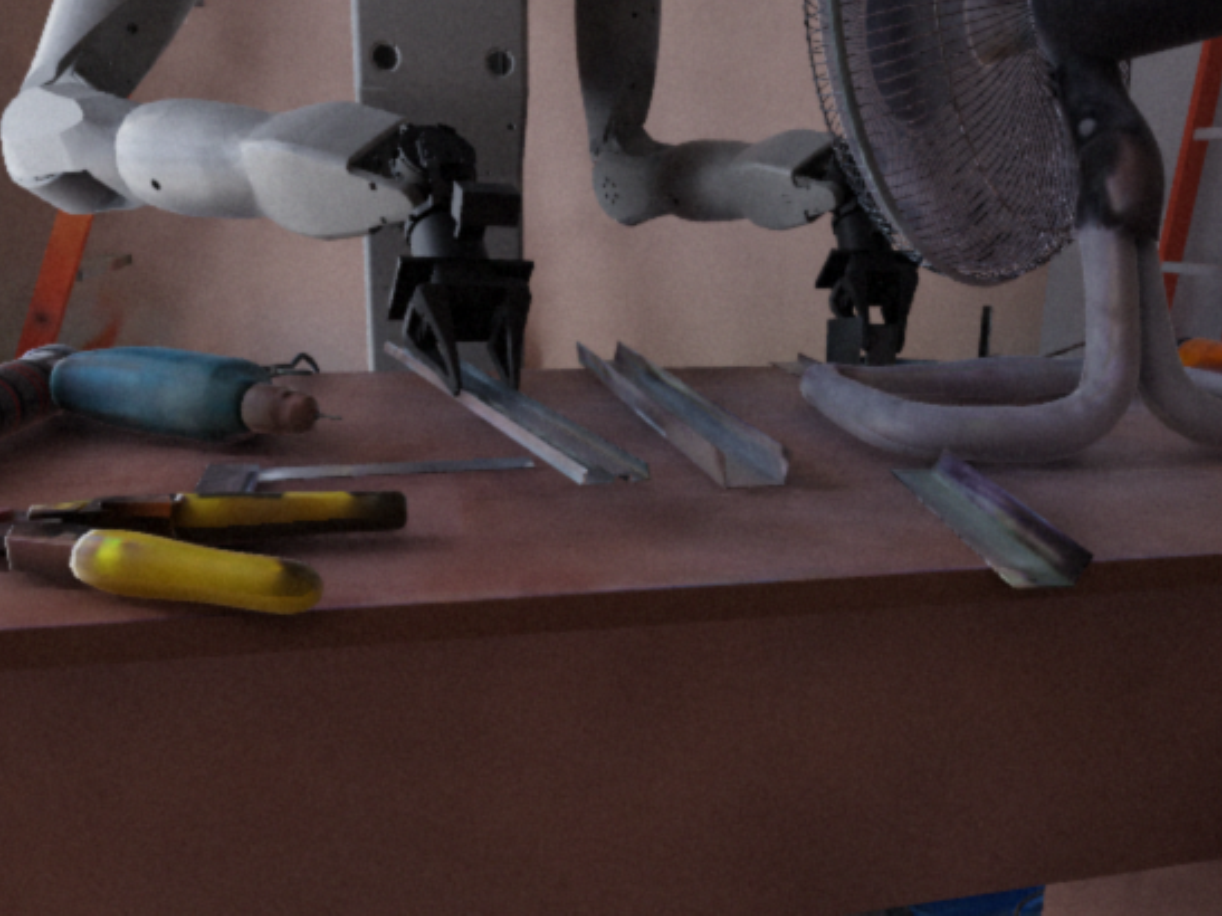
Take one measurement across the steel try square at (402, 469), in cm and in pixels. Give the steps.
Physical size ≈ 20.3 cm
Edge pixels: (201, 479), (533, 464)
Size in the image = √((533 - 201)² + (479 - 464)²) = 332 px
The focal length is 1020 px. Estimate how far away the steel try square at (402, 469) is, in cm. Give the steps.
Depth = focal length · physical size / size in the image = 1020 · 20.3 / 332 = 62.4 cm
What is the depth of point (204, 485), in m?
0.596
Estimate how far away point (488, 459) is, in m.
0.693
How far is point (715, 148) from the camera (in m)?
1.269
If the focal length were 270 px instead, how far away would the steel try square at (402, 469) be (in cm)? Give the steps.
Depth = focal length · physical size / size in the image = 270 · 20.3 / 332 = 16.5 cm
